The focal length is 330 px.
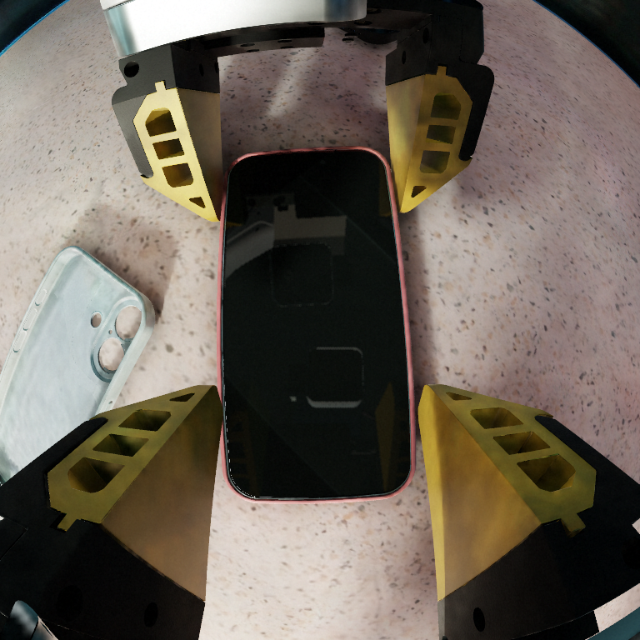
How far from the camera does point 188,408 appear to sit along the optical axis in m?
0.076

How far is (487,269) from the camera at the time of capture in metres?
0.140

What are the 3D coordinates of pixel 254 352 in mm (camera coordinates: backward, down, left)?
(-122, 12, 24)

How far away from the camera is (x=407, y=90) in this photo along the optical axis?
0.102m

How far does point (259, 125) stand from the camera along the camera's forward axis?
0.153 meters

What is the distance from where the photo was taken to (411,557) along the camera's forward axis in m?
0.117

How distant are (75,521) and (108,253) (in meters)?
0.142

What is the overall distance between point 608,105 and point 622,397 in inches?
9.94

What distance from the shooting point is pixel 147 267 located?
5.48 inches

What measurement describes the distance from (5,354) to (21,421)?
0.041 meters

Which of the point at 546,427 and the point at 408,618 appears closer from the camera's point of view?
the point at 546,427

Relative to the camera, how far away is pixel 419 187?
12.7 centimetres

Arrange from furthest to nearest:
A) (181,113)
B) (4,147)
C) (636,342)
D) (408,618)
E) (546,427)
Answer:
(4,147) → (636,342) → (408,618) → (181,113) → (546,427)

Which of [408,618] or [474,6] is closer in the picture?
[408,618]

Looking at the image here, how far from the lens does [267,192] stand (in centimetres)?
13.3

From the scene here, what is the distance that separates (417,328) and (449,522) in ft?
0.271

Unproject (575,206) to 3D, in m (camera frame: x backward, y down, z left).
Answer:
(-0.148, -0.067, -0.151)
